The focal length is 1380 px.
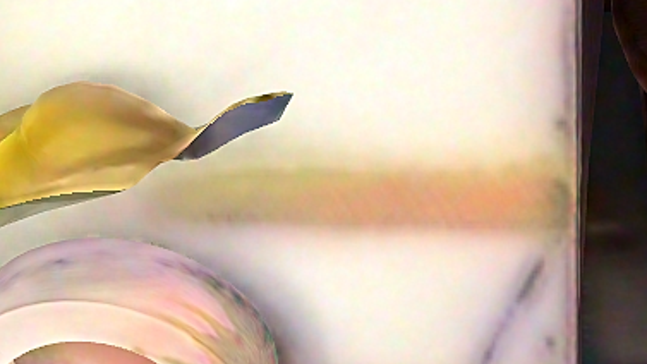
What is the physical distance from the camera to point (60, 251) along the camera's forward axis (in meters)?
0.455

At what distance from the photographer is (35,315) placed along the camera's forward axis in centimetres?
44.0

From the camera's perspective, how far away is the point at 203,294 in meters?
0.449

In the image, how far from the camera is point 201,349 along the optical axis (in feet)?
1.433

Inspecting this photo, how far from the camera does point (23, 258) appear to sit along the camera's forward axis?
0.462 metres

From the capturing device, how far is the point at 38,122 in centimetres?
41.1

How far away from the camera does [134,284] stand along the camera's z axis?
1.447ft

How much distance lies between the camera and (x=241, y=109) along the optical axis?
35.9 centimetres

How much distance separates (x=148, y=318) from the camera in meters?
0.433
